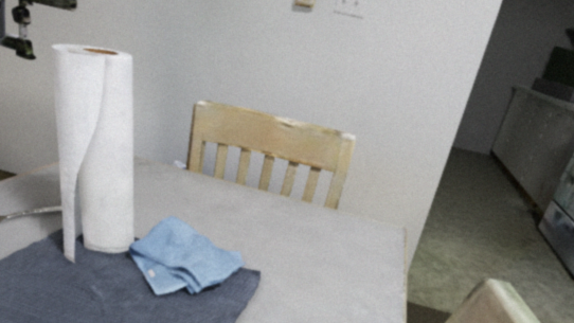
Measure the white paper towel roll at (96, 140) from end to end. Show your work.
Actual span ~ 28.0 cm
Edges: (91, 46), (103, 251)
Span in the image = sqrt((103 - 91)**2 + (251 - 46)**2) = 205 px
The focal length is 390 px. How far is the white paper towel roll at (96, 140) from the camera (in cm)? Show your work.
Distance = focal length * actual span / span in the image = 390 * 28.0 / 205 = 53.3 cm
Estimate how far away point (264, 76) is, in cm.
163.8
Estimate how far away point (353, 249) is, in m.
0.735
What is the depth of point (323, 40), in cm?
153.4
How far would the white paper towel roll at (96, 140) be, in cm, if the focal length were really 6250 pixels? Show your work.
Distance = focal length * actual span / span in the image = 6250 * 28.0 / 205 = 853.7 cm
